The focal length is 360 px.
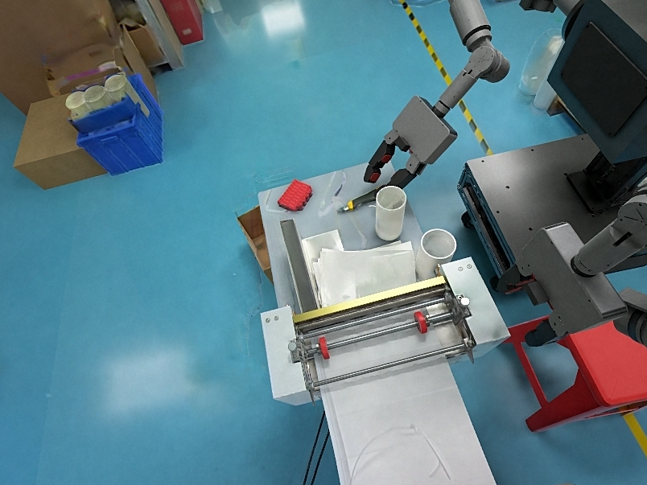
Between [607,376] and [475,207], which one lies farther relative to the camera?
[475,207]

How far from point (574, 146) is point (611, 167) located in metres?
0.254

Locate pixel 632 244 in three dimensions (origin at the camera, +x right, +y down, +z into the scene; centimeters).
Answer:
(41.9, 0.1, 50.1)

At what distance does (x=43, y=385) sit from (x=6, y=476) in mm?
354

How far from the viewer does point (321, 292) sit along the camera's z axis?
3.493 ft

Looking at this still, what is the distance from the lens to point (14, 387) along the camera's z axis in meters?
1.659

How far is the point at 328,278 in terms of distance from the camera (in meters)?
1.084

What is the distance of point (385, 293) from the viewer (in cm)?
83.5

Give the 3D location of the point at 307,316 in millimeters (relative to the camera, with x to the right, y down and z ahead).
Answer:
(-37, 170, 832)

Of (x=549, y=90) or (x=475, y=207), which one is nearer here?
(x=475, y=207)

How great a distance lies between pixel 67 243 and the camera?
2.010m

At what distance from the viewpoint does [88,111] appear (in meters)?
1.942

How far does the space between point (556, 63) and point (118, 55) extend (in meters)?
2.313

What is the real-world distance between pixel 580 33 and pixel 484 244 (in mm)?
783

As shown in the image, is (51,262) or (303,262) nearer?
(303,262)

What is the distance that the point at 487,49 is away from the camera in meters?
0.884

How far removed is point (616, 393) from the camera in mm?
993
